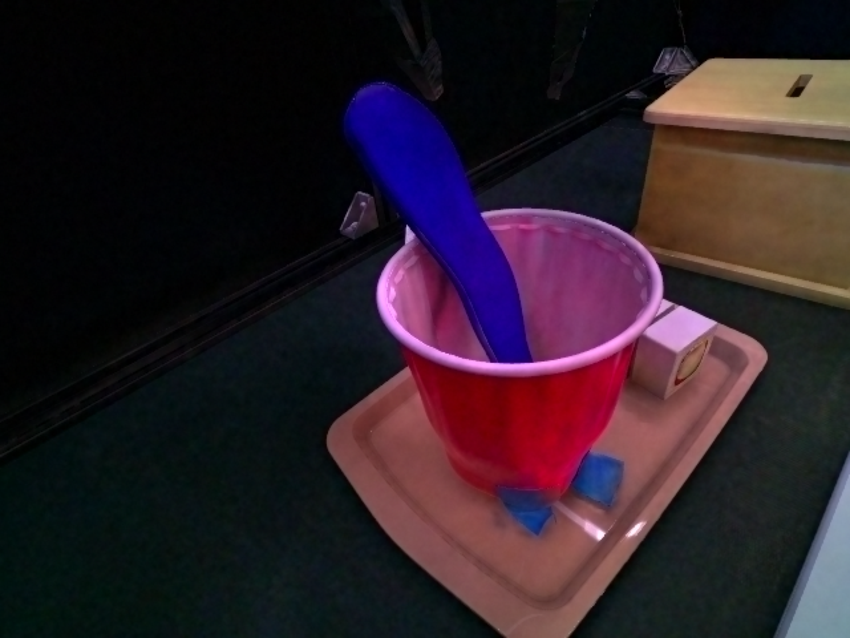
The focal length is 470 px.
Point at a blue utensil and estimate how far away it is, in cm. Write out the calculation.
Pixel: (403, 130)
Endpoints: (363, 86), (525, 335)
Size in pixels = √((525 - 363)² + (335 - 86)²) = 297 px
Real size ≈ 11.6 cm
Distance = focal length × real size / size in pixels = 470 × 11.6 / 297 = 18.4 cm
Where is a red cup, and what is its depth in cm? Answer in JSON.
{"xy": [599, 267], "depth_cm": 19.2}
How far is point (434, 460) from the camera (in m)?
0.242
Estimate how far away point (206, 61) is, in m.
0.293
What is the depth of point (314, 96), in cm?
35.2
